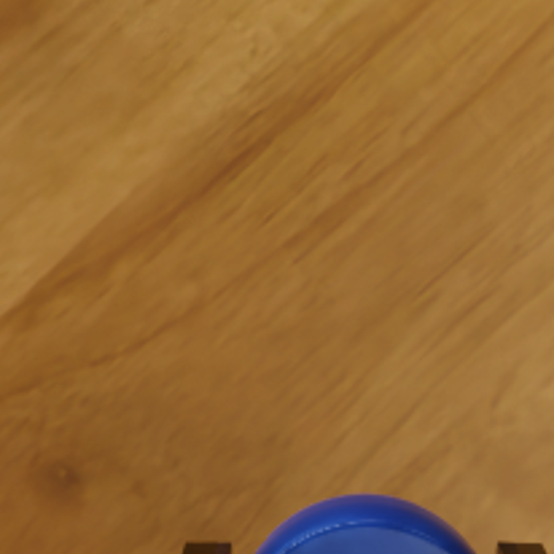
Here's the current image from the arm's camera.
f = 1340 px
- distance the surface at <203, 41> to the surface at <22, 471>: 9 centimeters
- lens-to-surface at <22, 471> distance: 27 centimeters
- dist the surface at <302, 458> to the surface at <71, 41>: 9 centimeters
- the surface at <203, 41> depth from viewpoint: 26 centimeters
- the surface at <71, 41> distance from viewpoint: 26 centimeters
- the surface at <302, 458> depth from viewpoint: 27 centimeters
